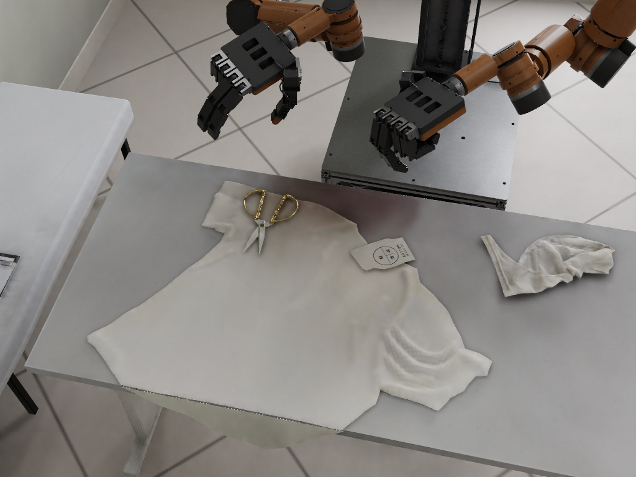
- The surface at <379, 137> vs the surface at <176, 110>: is the first one nearer the camera?
- yes
- What's the 3D distance the gold handled scissors at <261, 237> to the surface at <628, 476> (metres)? A rough figure will do.
- ~0.9 m
- What is the true 3D distance from the surface at <379, 137> to the surface at <176, 110> (metres)? A rough figure will do.
- ~1.6 m
- How far is the surface at <309, 163> away from the surface at <64, 126> (metres)? A rough figure will do.
- ~0.9 m
- the depth at the gold handled scissors at <261, 237> (metres)? A rough figure will do.
- ~1.9 m
- Estimate the distance from the camera to the surface at <628, 476>. In metres, please. A rough figure will do.
- ~1.5 m
